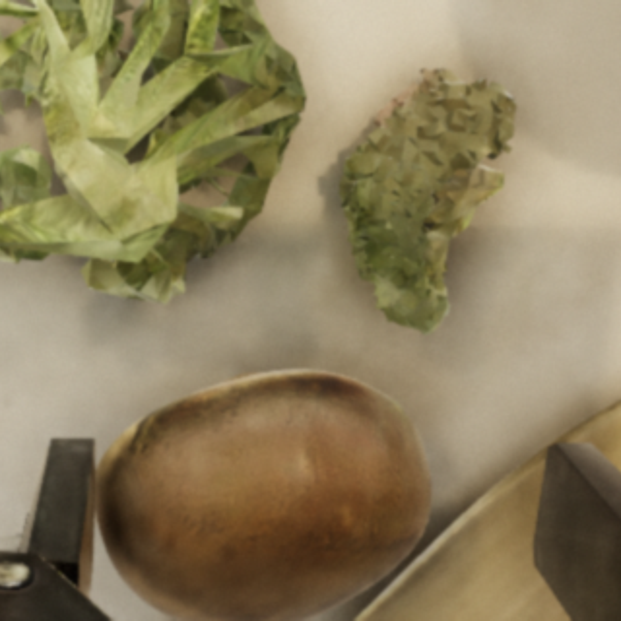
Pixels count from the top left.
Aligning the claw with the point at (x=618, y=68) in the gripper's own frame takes 5 centimeters right and 6 centimeters up.
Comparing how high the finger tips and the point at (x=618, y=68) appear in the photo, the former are lower.
